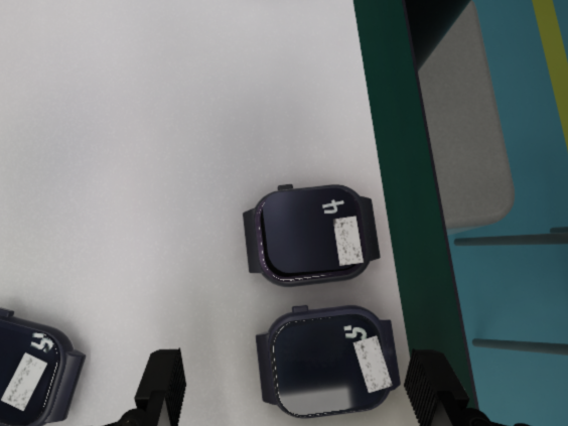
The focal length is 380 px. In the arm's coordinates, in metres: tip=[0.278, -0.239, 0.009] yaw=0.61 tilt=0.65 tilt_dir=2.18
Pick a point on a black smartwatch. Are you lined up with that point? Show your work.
Black smartwatch: pixel (11, 386)
Spot straight below the gripper: (288, 345)
Error right in the image ≈ -0.109 m
Error up in the image ≈ -0.016 m
Image right, in the arm's axes = (cos(yaw), sin(yaw)) = (cos(0.61), sin(0.61)) = (0.820, 0.573)
Image up, in the arm's axes = (-sin(yaw), cos(yaw)) = (-0.573, 0.820)
Move = error right × image right + error up × image up = -0.109 × (0.820, 0.573) + (-0.016) × (-0.573, 0.820) = (-0.080, -0.076) m
Target = tip + move = (0.278, -0.239) + (-0.080, -0.076) = (0.198, -0.315) m
Length of the move = √((-0.080)² + (-0.076)²) = 0.110 m
Lined up (within 0.02 m)? 0.110 ≥ 0.02, so no
